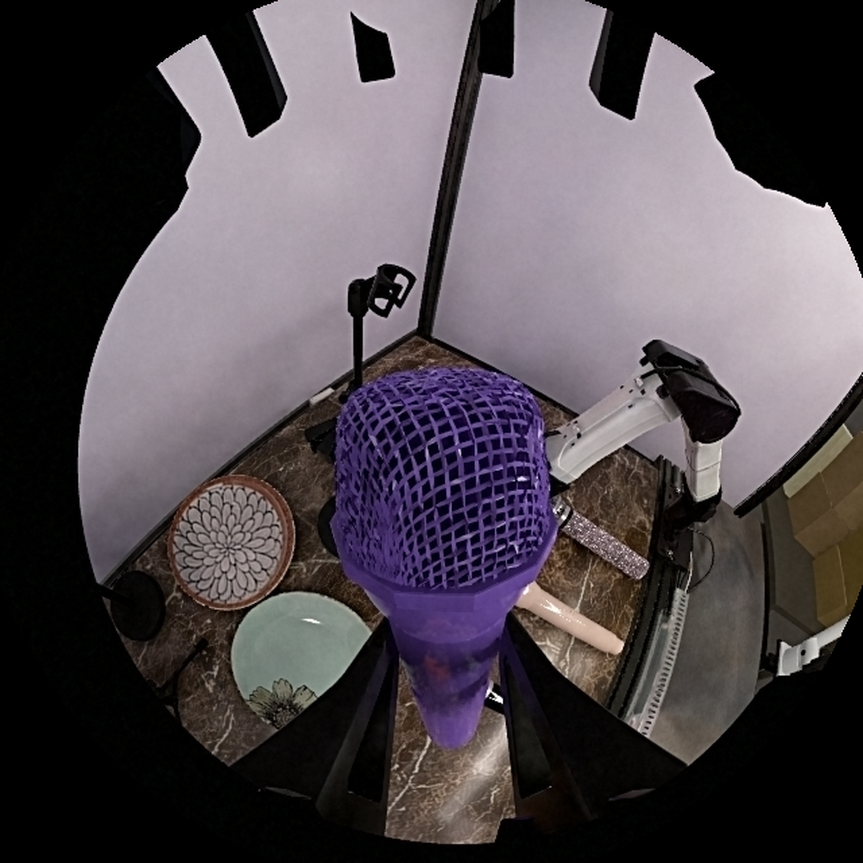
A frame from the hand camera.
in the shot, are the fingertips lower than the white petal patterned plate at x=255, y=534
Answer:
yes
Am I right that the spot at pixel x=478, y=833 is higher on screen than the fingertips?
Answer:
no
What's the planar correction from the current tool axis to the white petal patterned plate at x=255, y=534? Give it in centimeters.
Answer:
left by 27.2 centimeters, then down by 18.4 centimeters
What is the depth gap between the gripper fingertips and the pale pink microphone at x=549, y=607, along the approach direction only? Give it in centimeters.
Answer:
~20.3 centimeters
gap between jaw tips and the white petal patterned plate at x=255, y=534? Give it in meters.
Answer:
~0.418 meters
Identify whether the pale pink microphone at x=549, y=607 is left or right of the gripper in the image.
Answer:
right
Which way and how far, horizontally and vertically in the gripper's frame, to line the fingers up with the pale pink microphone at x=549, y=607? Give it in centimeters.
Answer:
right by 15.0 centimeters, then down by 25.3 centimeters
